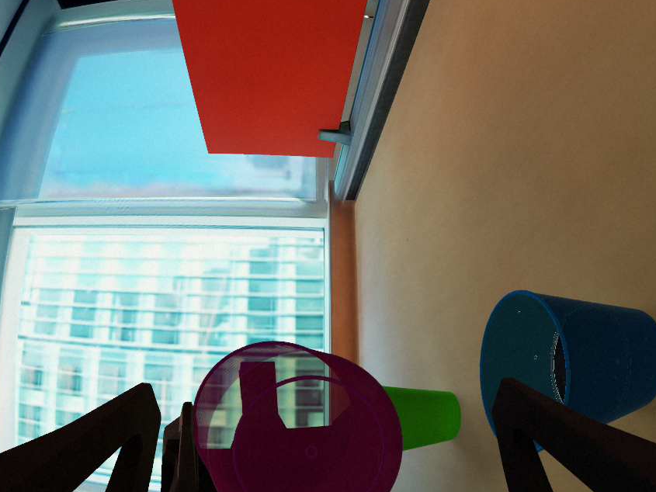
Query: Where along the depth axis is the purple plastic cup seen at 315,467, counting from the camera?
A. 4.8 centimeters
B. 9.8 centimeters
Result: B
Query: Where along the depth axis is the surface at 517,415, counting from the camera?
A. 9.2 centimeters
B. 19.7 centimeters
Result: A
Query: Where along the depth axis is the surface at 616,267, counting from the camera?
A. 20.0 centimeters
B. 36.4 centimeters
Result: A
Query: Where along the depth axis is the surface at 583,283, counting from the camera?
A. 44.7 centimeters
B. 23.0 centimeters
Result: B
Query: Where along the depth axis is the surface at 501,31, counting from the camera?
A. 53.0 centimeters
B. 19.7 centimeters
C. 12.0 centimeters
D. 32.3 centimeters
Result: D
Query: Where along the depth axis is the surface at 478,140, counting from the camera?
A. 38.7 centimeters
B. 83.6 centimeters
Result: A
